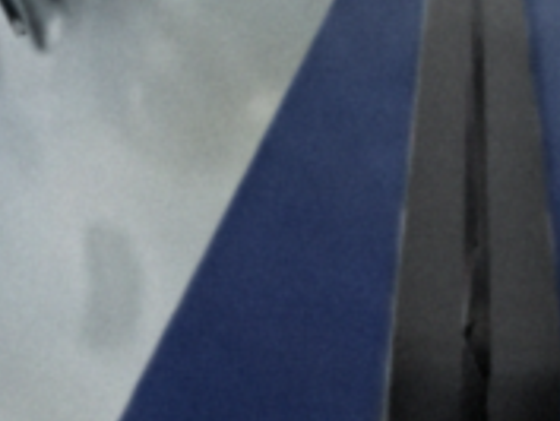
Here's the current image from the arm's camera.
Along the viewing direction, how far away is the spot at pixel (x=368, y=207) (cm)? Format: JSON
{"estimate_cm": 4.6}
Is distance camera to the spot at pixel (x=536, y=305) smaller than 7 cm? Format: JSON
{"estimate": true}
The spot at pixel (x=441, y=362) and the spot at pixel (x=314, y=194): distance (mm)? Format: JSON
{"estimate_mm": 10}
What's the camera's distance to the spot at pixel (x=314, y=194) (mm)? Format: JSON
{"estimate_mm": 47}
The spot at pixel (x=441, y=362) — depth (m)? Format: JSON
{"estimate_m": 0.039}
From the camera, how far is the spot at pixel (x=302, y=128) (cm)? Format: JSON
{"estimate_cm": 5.2}
